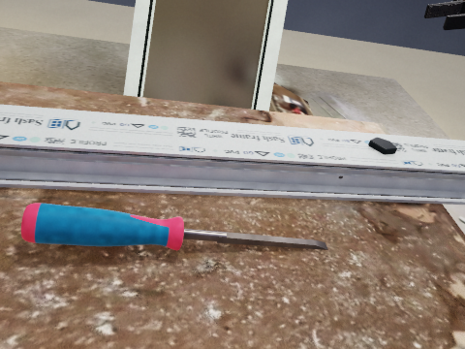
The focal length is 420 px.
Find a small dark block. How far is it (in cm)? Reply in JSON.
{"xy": [382, 144], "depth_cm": 48.6}
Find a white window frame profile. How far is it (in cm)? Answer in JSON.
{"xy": [77, 159], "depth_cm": 40.4}
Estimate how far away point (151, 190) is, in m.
0.42
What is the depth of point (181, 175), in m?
0.43
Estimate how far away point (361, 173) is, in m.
0.47
